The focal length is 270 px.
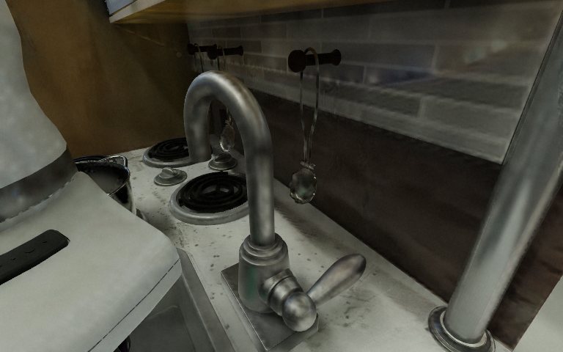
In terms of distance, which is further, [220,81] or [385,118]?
[385,118]

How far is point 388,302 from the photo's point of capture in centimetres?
24.7

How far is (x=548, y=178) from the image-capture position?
0.140m

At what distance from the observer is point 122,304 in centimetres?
8.0

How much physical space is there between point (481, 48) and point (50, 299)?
8.57 inches

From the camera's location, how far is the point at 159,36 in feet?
1.732

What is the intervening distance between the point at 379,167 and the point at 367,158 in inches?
0.63

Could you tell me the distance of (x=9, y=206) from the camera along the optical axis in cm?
8.8

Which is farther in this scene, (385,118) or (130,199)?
(130,199)

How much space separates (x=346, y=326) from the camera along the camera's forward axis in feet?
0.748

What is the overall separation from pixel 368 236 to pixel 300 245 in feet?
0.254

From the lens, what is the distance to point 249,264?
0.201 metres

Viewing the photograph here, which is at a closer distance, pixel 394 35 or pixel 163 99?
pixel 394 35

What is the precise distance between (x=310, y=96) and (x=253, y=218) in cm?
15.5

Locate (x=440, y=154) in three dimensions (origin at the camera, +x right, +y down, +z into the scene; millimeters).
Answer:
(124, -17, 213)

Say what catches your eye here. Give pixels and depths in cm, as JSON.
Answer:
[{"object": "stove knob", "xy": [166, 174], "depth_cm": 45.5}, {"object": "faucet", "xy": [261, 197], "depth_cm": 18.5}, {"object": "hanging ladle", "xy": [306, 177], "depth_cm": 28.8}, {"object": "tap lever", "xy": [298, 314], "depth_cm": 18.4}]

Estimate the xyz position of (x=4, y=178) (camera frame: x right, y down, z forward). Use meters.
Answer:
(-0.087, 0.001, 0.085)

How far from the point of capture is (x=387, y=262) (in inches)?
11.37
